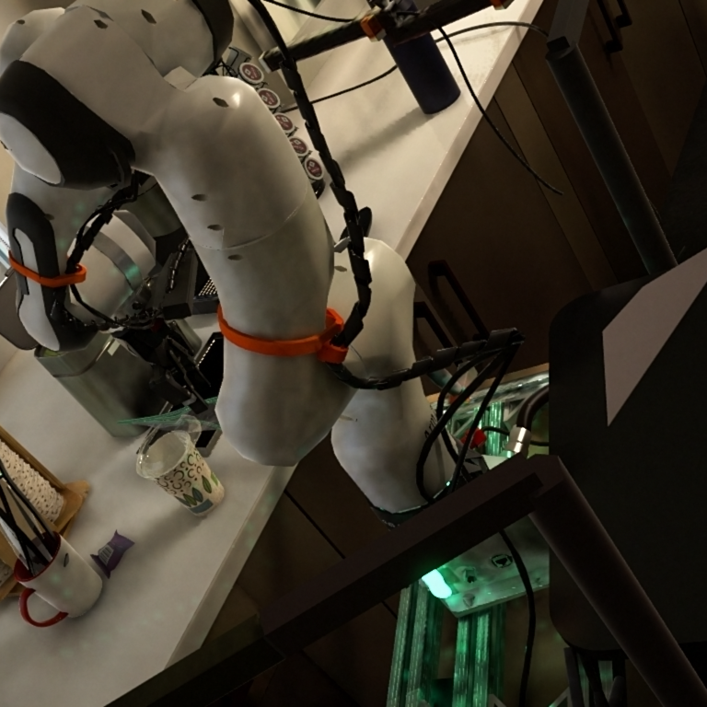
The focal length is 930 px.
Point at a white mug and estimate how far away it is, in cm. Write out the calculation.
Pixel: (58, 583)
Opposite edges: (21, 613), (80, 556)
Size in pixels = sqrt((80 - 21)^2 + (613 - 556)^2) = 82 px
Actual size ≈ 11.5 cm
Distance = focal length * actual size / size in pixels = 930 * 11.5 / 82 = 130.4 cm
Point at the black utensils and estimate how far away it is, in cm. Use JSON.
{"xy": [43, 523], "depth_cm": 135.9}
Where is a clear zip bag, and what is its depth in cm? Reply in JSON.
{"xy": [168, 453], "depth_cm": 140.1}
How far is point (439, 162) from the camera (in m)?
1.73
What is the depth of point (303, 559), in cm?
142.6
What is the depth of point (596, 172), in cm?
222.5
